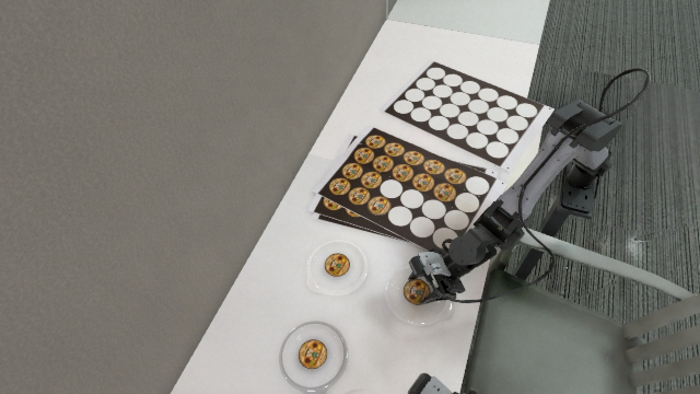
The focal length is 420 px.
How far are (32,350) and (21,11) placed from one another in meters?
0.419

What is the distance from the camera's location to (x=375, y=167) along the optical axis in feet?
4.025

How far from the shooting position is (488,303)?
128.4 centimetres

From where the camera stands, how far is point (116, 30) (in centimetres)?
54.4

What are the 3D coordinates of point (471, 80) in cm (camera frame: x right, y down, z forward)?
(41.5, -39.6, 143.2)

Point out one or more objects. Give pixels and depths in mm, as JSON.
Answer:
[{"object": "used sticker sheet", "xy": [482, 134], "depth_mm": 1286}, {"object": "clear plastic container lid", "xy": [421, 313], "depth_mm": 966}]

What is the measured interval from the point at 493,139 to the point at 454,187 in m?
0.231

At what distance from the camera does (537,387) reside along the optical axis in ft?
3.732

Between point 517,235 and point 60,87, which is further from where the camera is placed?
point 517,235

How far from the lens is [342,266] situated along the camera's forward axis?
1042 mm

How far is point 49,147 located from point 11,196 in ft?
0.226

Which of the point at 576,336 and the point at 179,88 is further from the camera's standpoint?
the point at 576,336

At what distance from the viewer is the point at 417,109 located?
1363mm

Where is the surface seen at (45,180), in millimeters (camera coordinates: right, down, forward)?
(-367, -20, 507)

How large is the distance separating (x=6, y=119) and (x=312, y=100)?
81.8 centimetres

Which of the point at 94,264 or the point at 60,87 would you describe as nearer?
the point at 60,87

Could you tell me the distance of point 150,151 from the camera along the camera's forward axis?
25.91 inches

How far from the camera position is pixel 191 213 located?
2.637 ft
